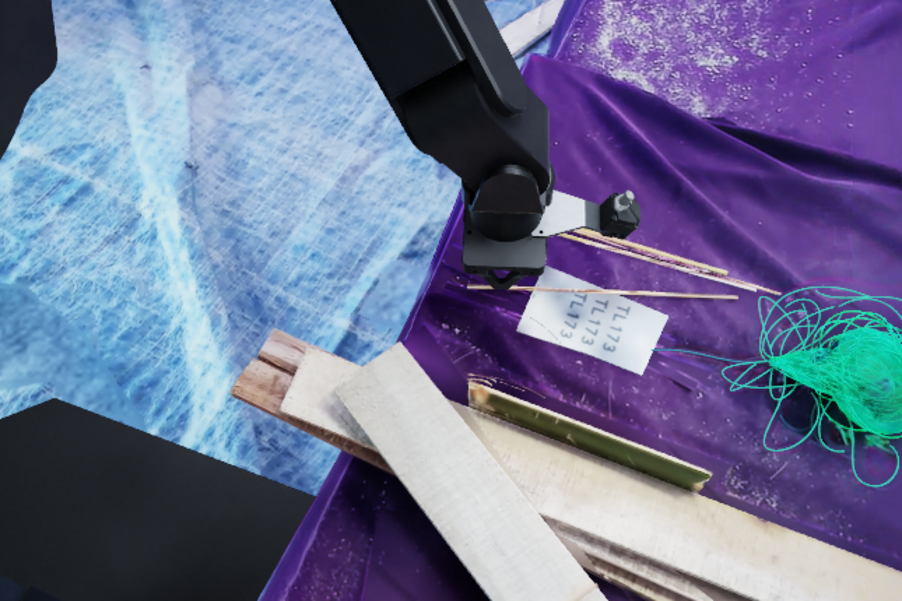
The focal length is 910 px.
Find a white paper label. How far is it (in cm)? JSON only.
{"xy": [625, 347], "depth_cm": 81.4}
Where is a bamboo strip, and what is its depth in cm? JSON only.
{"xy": [568, 433], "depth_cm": 74.7}
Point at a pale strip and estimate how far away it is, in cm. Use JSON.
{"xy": [620, 555], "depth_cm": 72.1}
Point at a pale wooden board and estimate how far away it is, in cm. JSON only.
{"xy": [444, 449], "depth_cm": 73.8}
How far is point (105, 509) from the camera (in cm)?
112.2
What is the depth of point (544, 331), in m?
0.82
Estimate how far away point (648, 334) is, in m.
0.82
